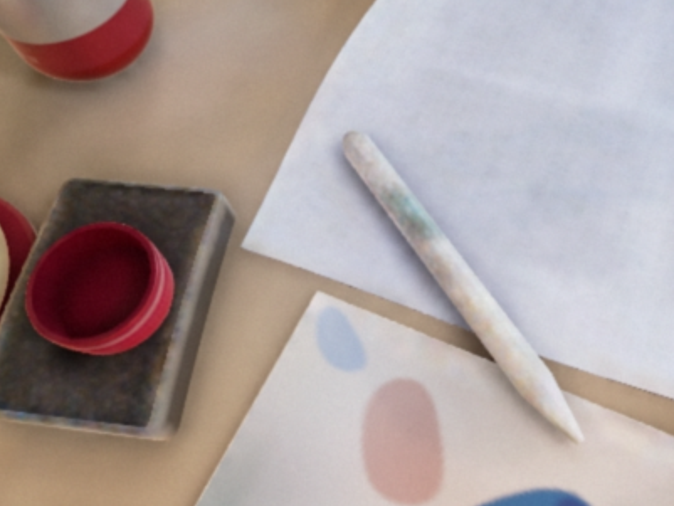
nearer of the surface at 348,204 and the white pen located at 523,365 - The white pen located at 523,365
the surface at 348,143 depth from viewpoint - 8.5 inches
the surface at 424,222 vs the surface at 350,126 farther - The surface at 350,126
measured depth of the surface at 51,310 - 7.3 inches
the surface at 631,150 distance from viewpoint - 8.3 inches
